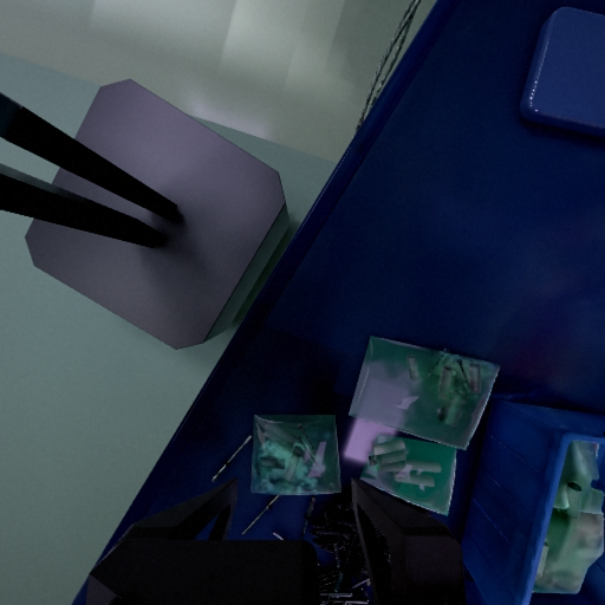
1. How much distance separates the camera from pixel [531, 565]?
12.5cm
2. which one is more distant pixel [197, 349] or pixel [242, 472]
pixel [197, 349]
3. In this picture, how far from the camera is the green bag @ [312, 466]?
15.8cm
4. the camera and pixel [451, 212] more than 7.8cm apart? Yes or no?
yes
